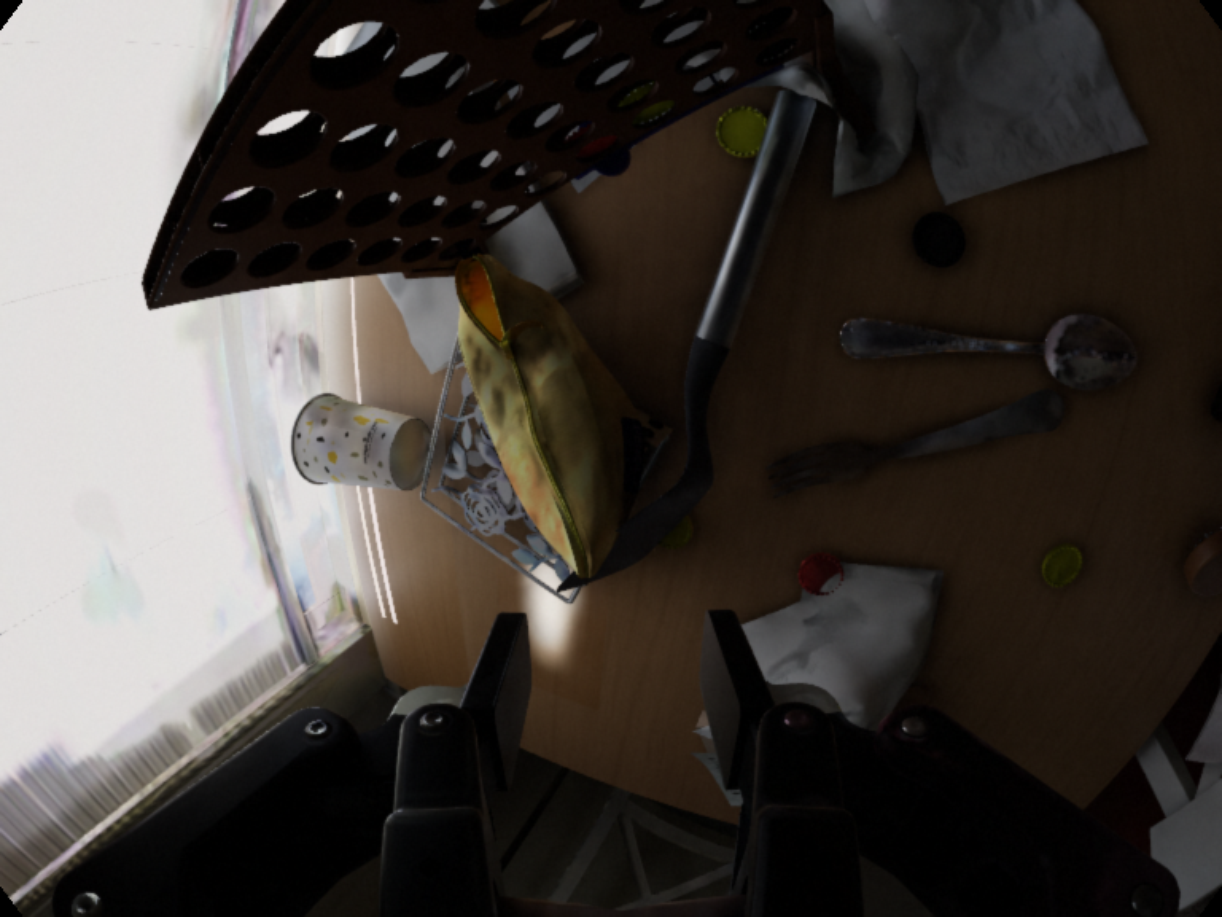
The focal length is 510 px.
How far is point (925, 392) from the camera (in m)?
0.266
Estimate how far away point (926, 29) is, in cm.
17.1
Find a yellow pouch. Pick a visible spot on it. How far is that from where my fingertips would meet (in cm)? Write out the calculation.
Where the fingertips would meet: pixel (615, 642), depth ≈ 11.6 cm
Yellow pouch: pixel (595, 443), depth ≈ 27.9 cm
Forward = object depth - fingertip depth = 27.9 - 11.6 = 16.3 cm
Right of the fingertips ≈ -0.9 cm
Down from the fingertips ≈ -5.2 cm
Straight-line distance = √(forward² + right² + down²) = √(16.3² + (-0.9)² + (-5.2)²) = 17.1 cm
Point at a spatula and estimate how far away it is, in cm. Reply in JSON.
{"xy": [747, 265], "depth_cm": 25.6}
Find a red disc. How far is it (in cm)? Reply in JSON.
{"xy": [825, 567], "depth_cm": 32.4}
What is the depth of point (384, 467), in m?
0.378
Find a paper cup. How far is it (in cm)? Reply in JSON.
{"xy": [333, 430], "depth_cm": 38.6}
